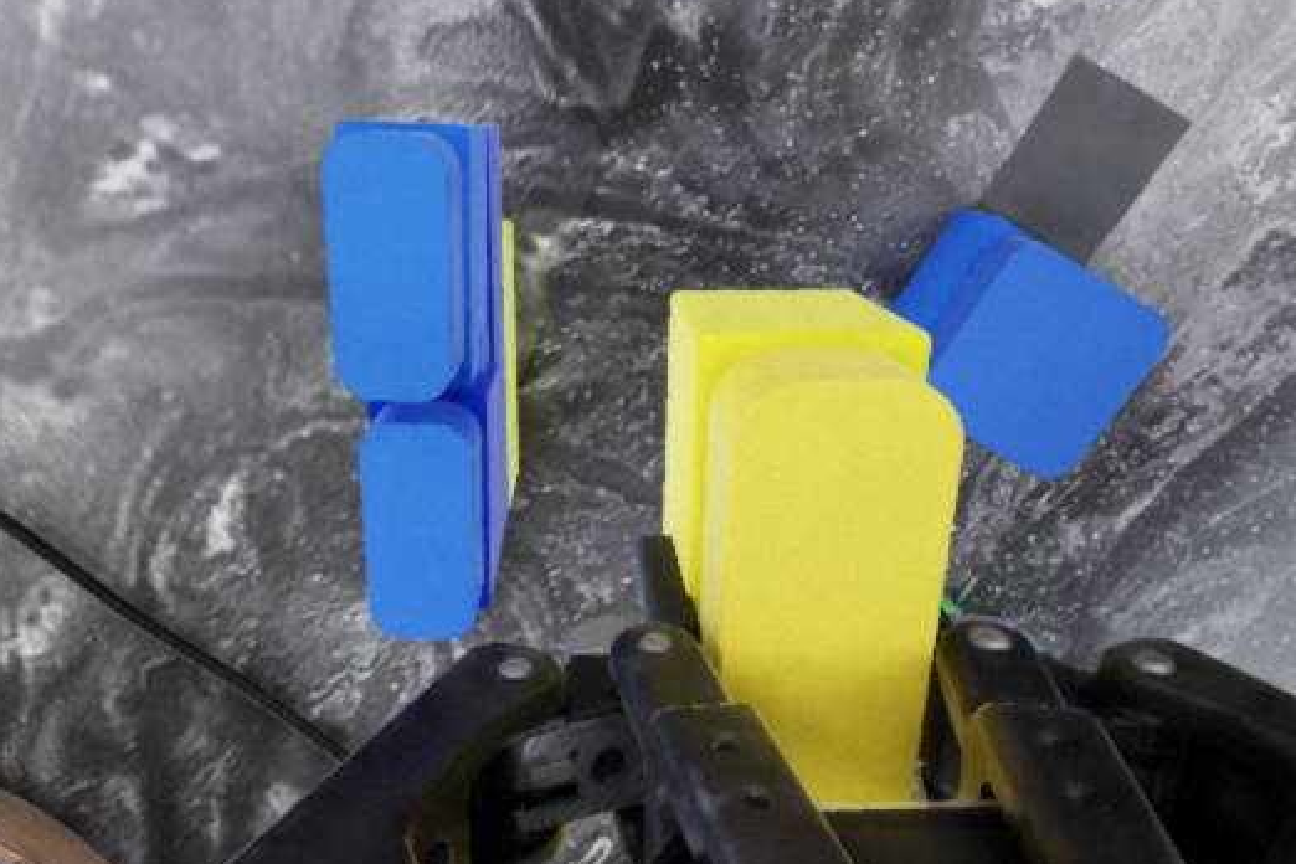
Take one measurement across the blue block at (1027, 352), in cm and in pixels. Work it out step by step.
True size ≈ 8.0 cm
Endpoints: (913, 277), (1116, 410)
Size in pixels = sqrt((1116 - 913)^2 + (410 - 277)^2) = 243 px
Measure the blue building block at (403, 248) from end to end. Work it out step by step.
True size ≈ 6.5 cm
Endpoints: (403, 122), (403, 401)
Size in pixels = 401 - 122 = 279 px
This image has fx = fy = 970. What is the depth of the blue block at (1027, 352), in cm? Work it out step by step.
Distance from the camera = focal length * true size / size in pixels = 970 * 8.0 / 243 = 31.9 cm
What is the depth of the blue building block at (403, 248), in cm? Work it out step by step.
Distance from the camera = focal length * true size / size in pixels = 970 * 6.5 / 279 = 22.6 cm
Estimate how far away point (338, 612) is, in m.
0.407
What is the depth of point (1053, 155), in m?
0.334
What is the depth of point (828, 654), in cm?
12.6
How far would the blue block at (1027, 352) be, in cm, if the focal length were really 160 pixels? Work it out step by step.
Distance from the camera = focal length * true size / size in pixels = 160 * 8.0 / 243 = 5.3 cm
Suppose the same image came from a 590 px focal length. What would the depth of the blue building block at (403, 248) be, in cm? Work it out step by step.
Distance from the camera = focal length * true size / size in pixels = 590 * 6.5 / 279 = 13.7 cm
